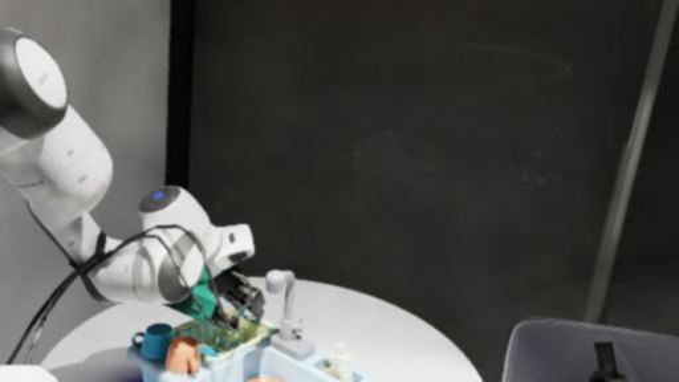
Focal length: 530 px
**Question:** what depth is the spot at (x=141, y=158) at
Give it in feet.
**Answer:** 5.7 feet, roughly.

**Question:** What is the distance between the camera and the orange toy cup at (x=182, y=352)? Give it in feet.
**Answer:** The camera is 2.9 feet from the orange toy cup at (x=182, y=352).

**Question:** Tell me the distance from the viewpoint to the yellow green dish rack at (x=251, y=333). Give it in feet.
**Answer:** It's about 3.6 feet away.

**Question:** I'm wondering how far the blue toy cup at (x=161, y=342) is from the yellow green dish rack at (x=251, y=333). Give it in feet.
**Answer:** ~0.7 feet

